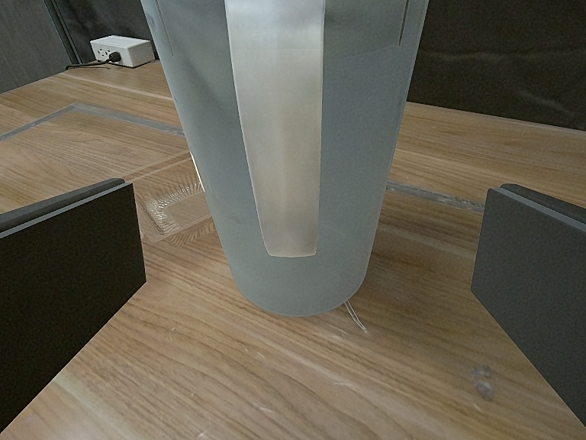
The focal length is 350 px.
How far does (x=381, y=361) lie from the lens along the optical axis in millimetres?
277

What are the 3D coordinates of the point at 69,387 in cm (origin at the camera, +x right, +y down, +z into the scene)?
(-17.3, 13.0, 27.2)

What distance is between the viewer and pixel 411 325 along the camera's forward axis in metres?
0.299

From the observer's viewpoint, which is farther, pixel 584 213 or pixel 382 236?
pixel 382 236

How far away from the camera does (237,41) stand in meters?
0.113

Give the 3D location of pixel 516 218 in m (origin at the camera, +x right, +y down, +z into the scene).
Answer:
(0.046, 0.000, 0.073)

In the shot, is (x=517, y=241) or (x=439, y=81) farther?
(x=439, y=81)

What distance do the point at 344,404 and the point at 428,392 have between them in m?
0.063

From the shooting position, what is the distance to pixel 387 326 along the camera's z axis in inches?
11.78

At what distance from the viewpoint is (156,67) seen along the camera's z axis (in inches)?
33.14

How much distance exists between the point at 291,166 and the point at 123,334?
252 millimetres

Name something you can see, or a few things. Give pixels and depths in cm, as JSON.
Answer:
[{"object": "white power outlet box", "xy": [130, 53], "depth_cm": 81.9}]

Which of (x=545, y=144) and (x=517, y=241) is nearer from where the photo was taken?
(x=517, y=241)

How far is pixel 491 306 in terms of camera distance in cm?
8.2

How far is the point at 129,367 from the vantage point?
28.2cm

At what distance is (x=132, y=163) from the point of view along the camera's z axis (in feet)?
1.694

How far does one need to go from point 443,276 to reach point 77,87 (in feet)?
2.698

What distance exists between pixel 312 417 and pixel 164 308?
6.40 inches
